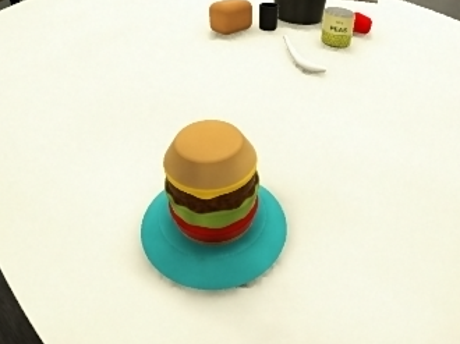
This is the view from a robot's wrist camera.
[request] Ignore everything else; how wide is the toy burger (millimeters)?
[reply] Probably around 50 mm.
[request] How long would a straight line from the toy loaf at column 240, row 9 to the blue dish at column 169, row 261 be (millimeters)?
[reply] That's roughly 385 mm.
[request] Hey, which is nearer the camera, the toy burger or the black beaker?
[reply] Should be the toy burger.
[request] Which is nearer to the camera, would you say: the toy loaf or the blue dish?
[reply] the blue dish
